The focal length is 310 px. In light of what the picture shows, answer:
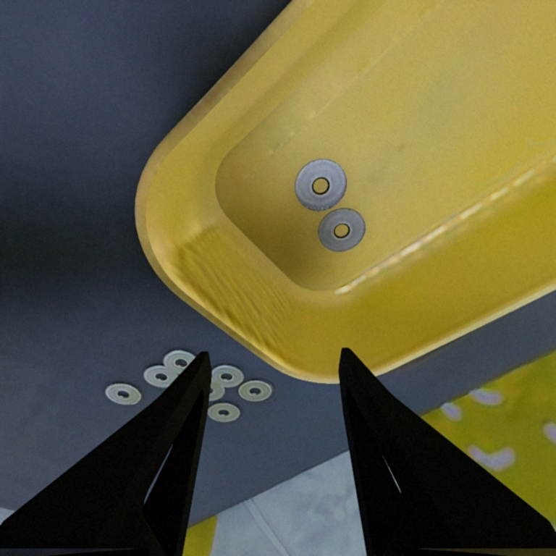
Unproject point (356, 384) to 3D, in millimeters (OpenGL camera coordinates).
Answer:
(26, -35, -101)

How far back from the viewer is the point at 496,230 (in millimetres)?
184

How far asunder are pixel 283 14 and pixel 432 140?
11.7 centimetres

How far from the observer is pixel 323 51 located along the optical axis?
14.8 cm

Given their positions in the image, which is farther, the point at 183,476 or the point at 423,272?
the point at 423,272

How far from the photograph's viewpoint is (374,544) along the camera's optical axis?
0.091 m

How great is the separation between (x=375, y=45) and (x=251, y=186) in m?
0.091

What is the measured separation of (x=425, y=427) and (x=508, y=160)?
176mm

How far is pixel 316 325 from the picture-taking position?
21.5cm

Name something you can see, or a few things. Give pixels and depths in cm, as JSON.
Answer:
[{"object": "washer", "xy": [114, 389], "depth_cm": 28.7}]

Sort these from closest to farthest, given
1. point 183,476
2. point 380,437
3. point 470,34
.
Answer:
point 380,437 < point 183,476 < point 470,34

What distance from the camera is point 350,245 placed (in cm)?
20.6

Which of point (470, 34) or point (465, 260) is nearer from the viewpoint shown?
point (470, 34)

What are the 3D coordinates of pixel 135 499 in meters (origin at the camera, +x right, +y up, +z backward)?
(-0.031, -0.048, -0.067)

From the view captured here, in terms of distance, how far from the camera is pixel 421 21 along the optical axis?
0.471ft

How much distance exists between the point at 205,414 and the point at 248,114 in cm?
14.3

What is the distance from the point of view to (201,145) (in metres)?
0.146

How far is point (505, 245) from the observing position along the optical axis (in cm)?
17.6
